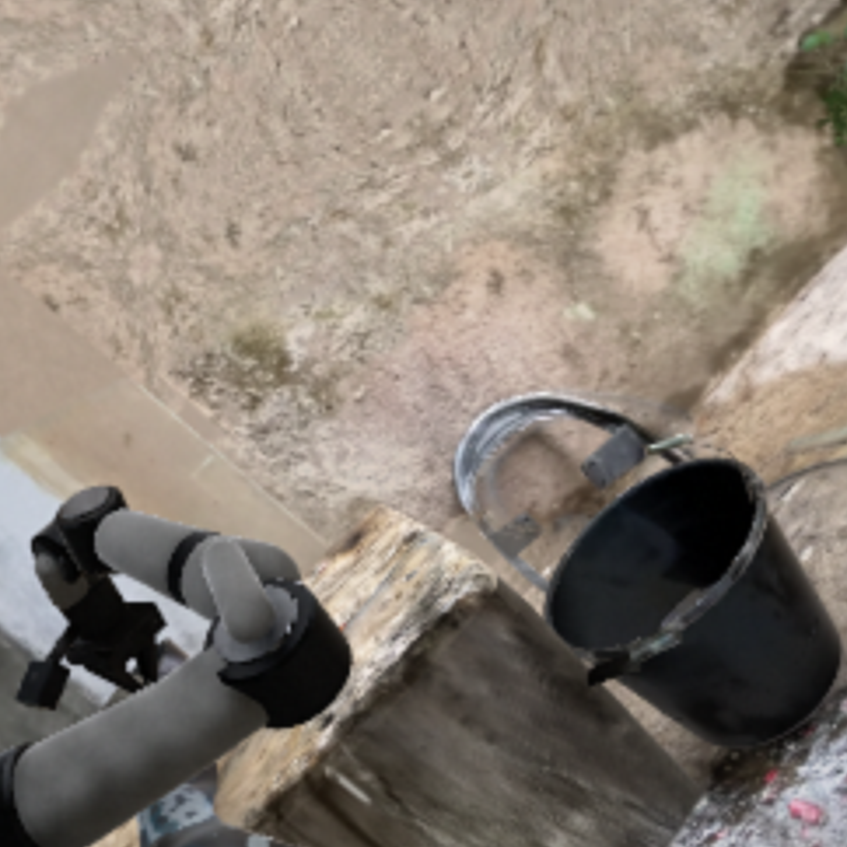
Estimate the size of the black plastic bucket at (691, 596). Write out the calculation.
Real size ≈ 33.3 cm
Opposite edges: (624, 490), (752, 747)
Size in the image = √((752 − 624)² + (747 − 490)²) = 287 px
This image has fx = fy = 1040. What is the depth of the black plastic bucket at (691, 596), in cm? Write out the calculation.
Distance from the camera = focal length × real size / size in the image = 1040 × 33.3 / 287 = 120.7 cm
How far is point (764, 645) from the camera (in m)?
1.078
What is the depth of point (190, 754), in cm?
68.5
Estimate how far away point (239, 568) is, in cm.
72.4
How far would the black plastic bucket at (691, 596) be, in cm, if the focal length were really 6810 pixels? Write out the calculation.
Distance from the camera = focal length × real size / size in the image = 6810 × 33.3 / 287 = 790.1 cm
